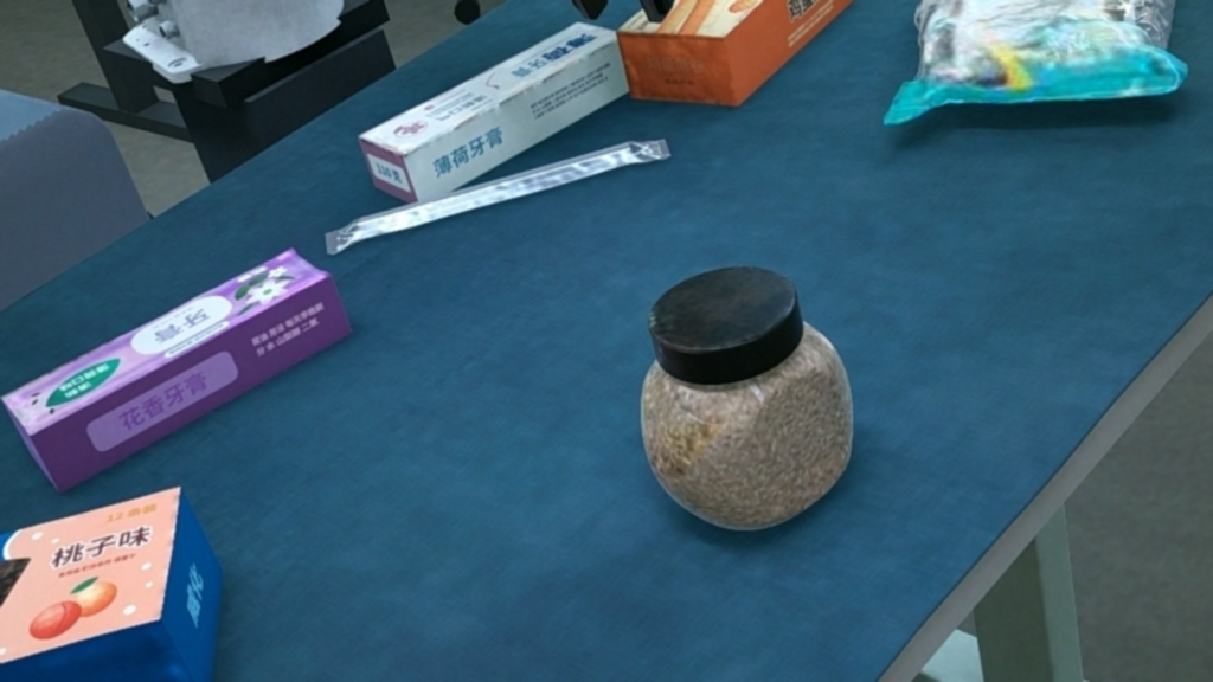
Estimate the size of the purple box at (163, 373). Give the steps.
Actual size ≈ 18.9 cm
Edges: (27, 447), (333, 281)
Size in pixels = sqrt((333 - 27)^2 + (447 - 281)^2) = 348 px
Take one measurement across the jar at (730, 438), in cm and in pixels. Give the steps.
Actual size ≈ 9.3 cm
Edges: (648, 460), (852, 406)
Size in pixels = sqrt((852 - 648)^2 + (460 - 406)^2) = 211 px
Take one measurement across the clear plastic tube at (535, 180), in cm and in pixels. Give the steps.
Actual size ≈ 23.0 cm
Edges: (326, 242), (666, 143)
Size in pixels = sqrt((666 - 326)^2 + (242 - 143)^2) = 354 px
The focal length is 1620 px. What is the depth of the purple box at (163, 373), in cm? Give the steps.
Distance = focal length * actual size / size in pixels = 1620 * 18.9 / 348 = 88.0 cm
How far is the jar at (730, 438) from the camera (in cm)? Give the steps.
Distance = focal length * actual size / size in pixels = 1620 * 9.3 / 211 = 71.4 cm
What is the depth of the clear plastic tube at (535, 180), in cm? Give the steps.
Distance = focal length * actual size / size in pixels = 1620 * 23.0 / 354 = 105.3 cm
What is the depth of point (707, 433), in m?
0.680
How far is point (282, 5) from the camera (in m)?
1.317
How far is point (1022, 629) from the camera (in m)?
1.469
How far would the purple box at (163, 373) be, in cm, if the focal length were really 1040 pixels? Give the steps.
Distance = focal length * actual size / size in pixels = 1040 * 18.9 / 348 = 56.5 cm
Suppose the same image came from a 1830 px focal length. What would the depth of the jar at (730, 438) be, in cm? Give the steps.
Distance = focal length * actual size / size in pixels = 1830 * 9.3 / 211 = 80.7 cm
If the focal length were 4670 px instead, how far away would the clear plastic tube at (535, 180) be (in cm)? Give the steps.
Distance = focal length * actual size / size in pixels = 4670 * 23.0 / 354 = 303.4 cm
